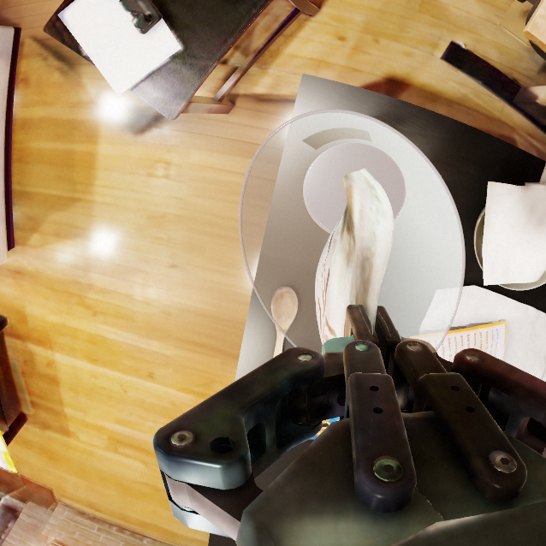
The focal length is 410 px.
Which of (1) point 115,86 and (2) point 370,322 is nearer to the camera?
(2) point 370,322

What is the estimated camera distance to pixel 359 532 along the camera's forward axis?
60 millimetres

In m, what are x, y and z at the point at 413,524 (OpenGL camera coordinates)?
(0.026, -0.044, -0.061)

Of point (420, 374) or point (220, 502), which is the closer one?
point (220, 502)

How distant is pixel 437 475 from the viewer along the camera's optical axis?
0.073m

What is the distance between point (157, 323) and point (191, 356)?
212mm

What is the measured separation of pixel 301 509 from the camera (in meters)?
0.067

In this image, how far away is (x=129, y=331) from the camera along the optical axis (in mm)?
1771

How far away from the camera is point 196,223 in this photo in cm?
152.3

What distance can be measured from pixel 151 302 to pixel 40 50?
118.9cm

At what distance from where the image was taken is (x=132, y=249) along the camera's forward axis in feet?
5.283

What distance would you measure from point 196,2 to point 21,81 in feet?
3.413

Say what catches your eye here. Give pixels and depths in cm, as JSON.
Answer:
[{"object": "pouch", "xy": [336, 287], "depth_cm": 22.0}, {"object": "white paper", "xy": [100, 12], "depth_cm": 85.2}, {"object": "black bracket", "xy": [141, 12], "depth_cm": 82.4}]

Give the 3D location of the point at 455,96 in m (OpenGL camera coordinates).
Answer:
(0.568, 0.608, -1.184)

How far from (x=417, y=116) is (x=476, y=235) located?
0.201 meters

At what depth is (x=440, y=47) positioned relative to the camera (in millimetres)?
1134

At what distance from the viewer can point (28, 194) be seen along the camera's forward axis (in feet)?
5.217

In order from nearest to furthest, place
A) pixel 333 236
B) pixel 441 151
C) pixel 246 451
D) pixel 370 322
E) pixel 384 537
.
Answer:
pixel 384 537, pixel 246 451, pixel 370 322, pixel 333 236, pixel 441 151
